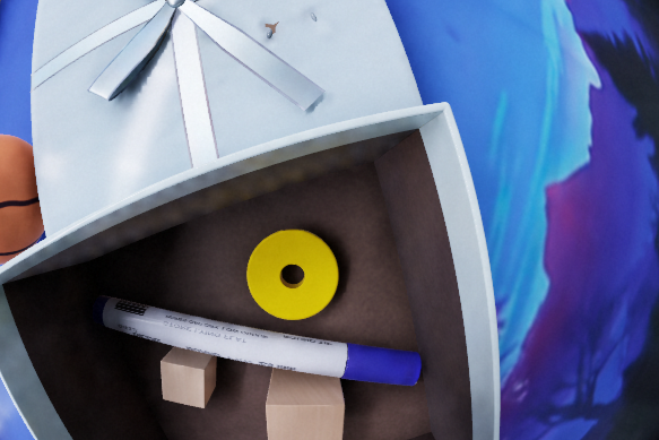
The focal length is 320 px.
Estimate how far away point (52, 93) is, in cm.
8.9
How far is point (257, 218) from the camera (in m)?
0.128
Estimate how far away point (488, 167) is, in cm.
12.5
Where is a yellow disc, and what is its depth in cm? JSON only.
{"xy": [294, 241], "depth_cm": 12.2}
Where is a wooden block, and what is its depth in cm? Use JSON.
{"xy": [314, 436], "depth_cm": 11.2}
